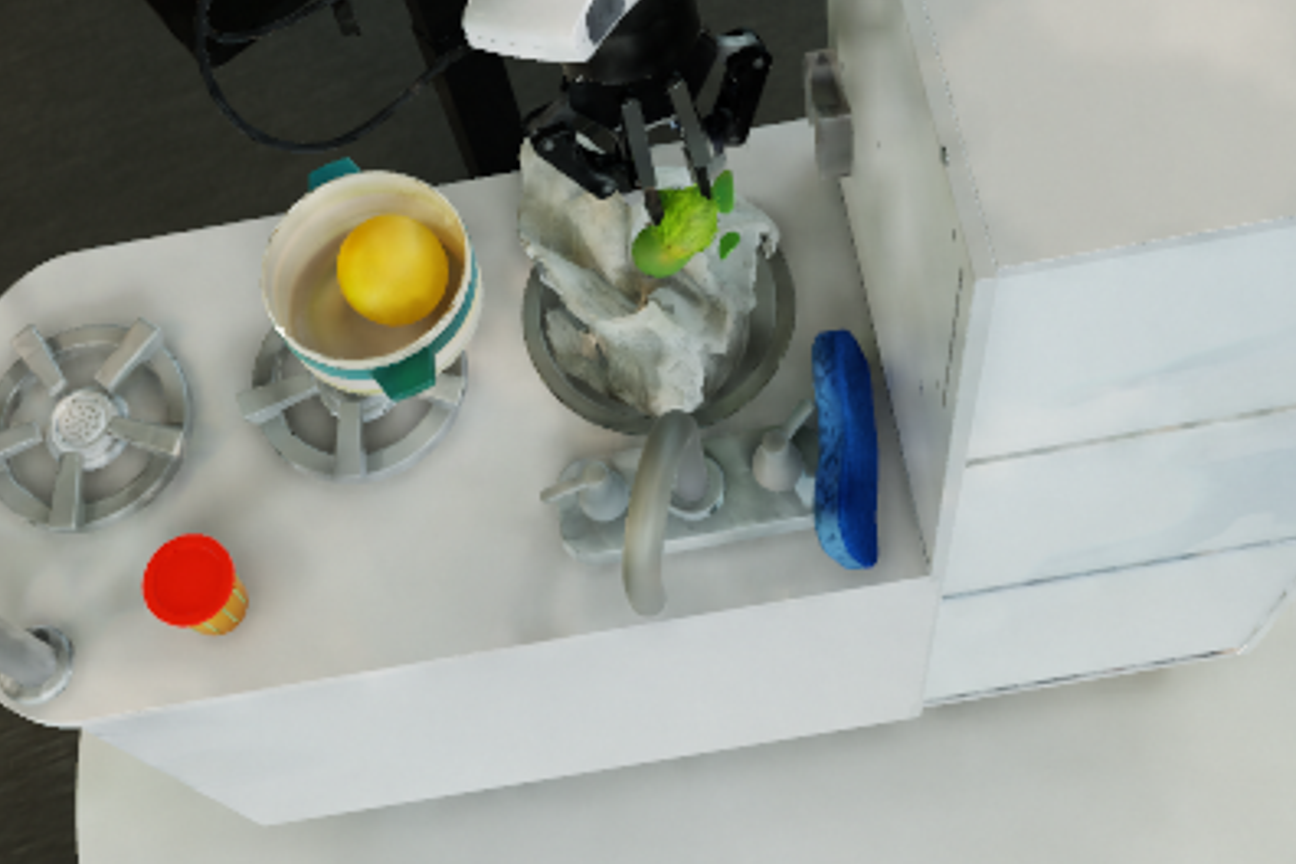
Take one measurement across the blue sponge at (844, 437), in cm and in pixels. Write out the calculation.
Real size ≈ 13.0 cm
Edge pixels: (844, 331), (844, 569)
Size in the image = 569 − 331 = 238 px
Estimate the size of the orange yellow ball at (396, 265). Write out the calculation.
Real size ≈ 6.4 cm
Edge pixels: (353, 309), (431, 230)
Size in the image = √((431 − 353)² + (309 − 230)²) = 111 px
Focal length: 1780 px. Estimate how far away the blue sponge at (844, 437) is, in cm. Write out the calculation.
Depth = focal length × real size / size in the image = 1780 × 13.0 / 238 = 97.2 cm
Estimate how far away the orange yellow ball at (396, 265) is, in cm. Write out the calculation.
Depth = focal length × real size / size in the image = 1780 × 6.4 / 111 = 102.6 cm
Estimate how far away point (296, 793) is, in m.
1.261
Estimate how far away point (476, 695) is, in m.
1.083
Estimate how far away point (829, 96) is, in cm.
97.7
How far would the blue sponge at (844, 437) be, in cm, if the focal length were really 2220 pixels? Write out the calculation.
Depth = focal length × real size / size in the image = 2220 × 13.0 / 238 = 121.3 cm
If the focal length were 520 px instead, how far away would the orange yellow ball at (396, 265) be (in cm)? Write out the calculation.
Depth = focal length × real size / size in the image = 520 × 6.4 / 111 = 30.0 cm
